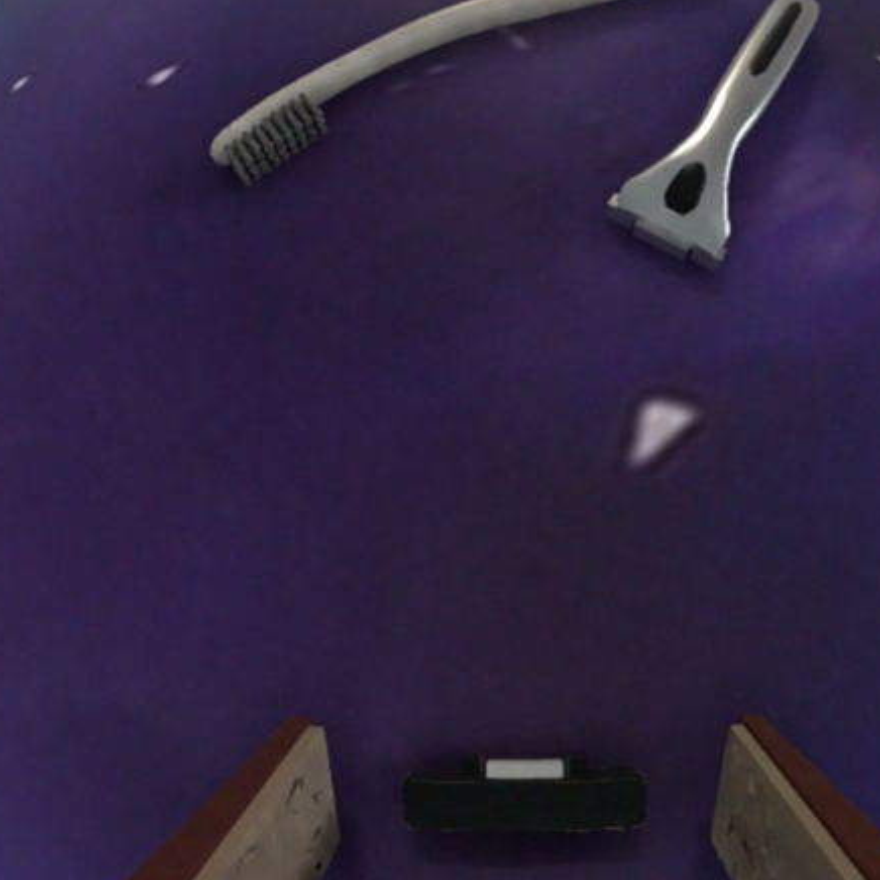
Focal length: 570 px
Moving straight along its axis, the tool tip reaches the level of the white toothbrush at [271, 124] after 1.7in.
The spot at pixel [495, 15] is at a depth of 4.8in.
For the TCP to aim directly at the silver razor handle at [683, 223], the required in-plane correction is 1.3in right and 3.8in up.
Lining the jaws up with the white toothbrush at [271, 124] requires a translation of 2.4in left and 5.2in up.
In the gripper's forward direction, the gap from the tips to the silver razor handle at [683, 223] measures 1.3in.
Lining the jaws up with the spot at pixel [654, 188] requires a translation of 1.0in right and 4.1in up.
